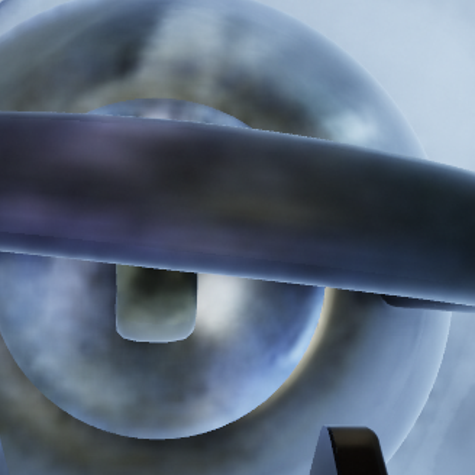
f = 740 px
What's the fingertip-to-target distance if the target is the spot at pixel 133,469? Roughly is fine. Answer: I estimate 8 centimetres.
What's the remaining forward stroke to the spot at pixel 26,398? Roughly is fine. Answer: I'd say 5 centimetres.
What's the sideways correction so the jaws line up with the spot at pixel 26,398? Roughly is fine. Answer: Maybe 3 centimetres to the left.
